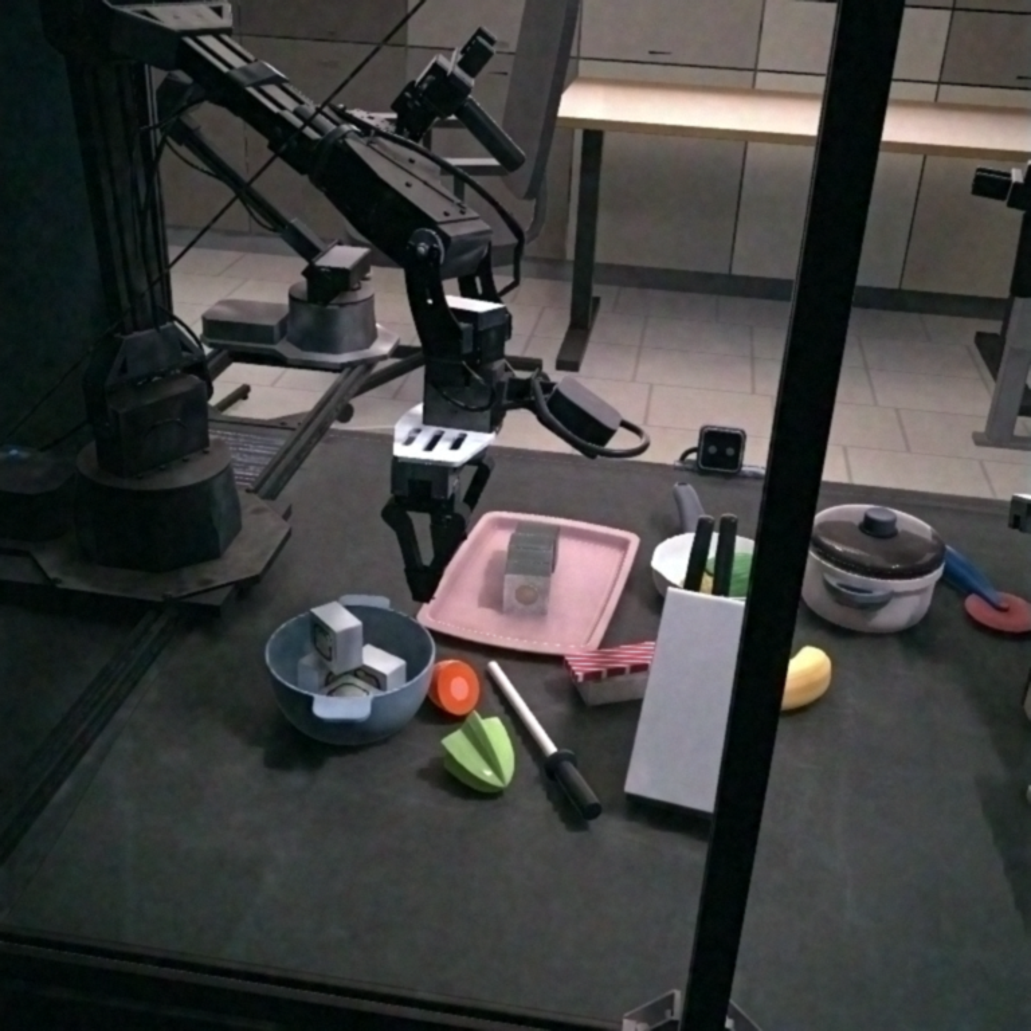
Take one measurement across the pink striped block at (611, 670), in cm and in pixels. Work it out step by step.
True size ≈ 4.0 cm
Edge pixels: (608, 648), (616, 701)
Size in the image = √((616 − 608)² + (701 − 648)²) = 54 px
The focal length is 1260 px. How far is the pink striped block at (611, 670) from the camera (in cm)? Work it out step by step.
Distance from the camera = focal length × true size / size in the image = 1260 × 4.0 / 54 = 93.3 cm
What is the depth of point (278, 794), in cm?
82.5
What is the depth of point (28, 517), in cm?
103.3
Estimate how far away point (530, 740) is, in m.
0.888
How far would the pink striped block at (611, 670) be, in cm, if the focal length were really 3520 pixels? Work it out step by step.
Distance from the camera = focal length × true size / size in the image = 3520 × 4.0 / 54 = 260.7 cm
